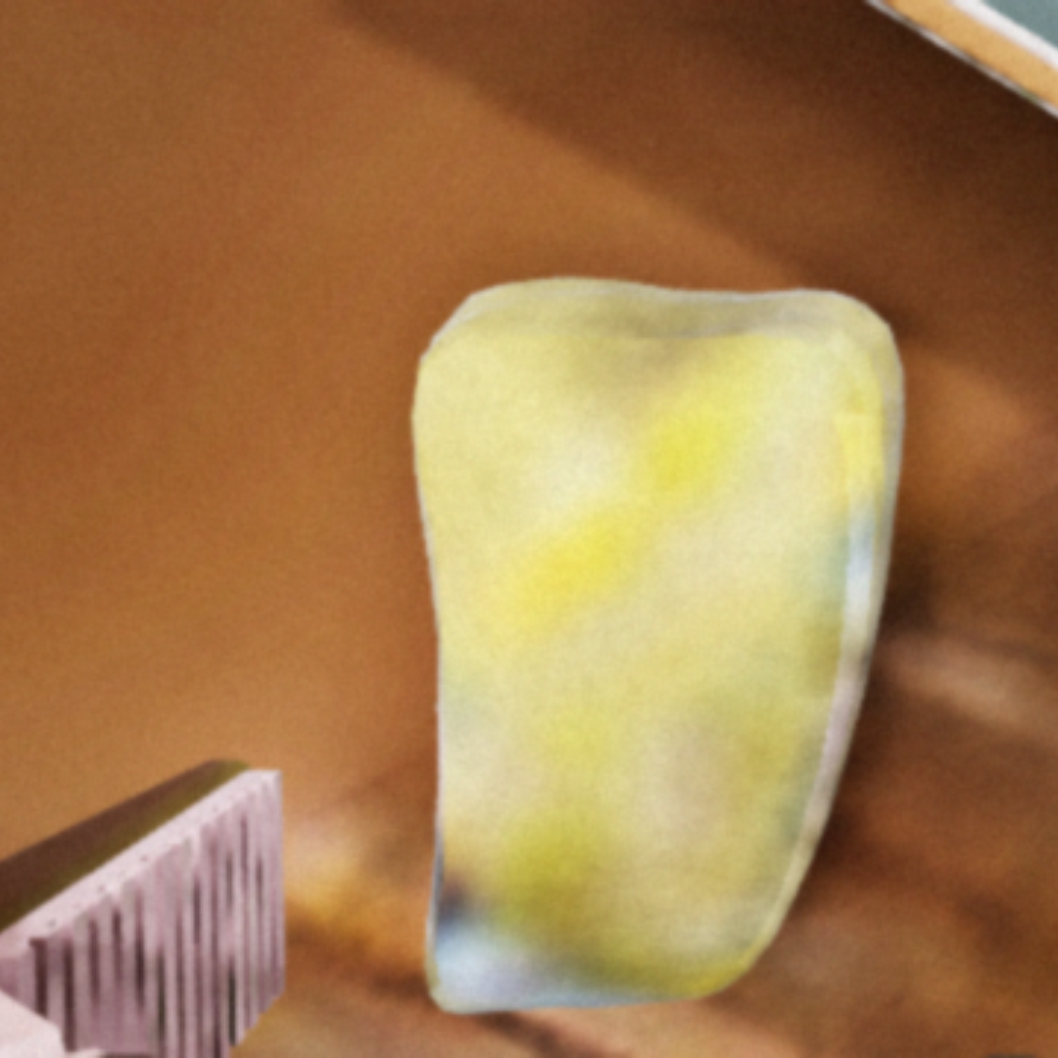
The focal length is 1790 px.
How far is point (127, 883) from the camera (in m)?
0.12
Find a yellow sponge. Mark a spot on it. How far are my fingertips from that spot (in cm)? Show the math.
Where the fingertips would meet: pixel (696, 853), depth ≈ 16.5 cm
Yellow sponge: pixel (659, 630), depth ≈ 22.9 cm
Forward = object depth − fingertip depth = 22.9 − 16.5 = 6.4 cm
Right of the fingertips ≈ -0.7 cm
Down from the fingertips ≈ -1.7 cm
Distance = √(forward² + right² + down²) = √(6.4² + (-0.7)² + (-1.7)²) = 6.7 cm
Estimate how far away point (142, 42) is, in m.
0.23
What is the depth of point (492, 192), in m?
0.24
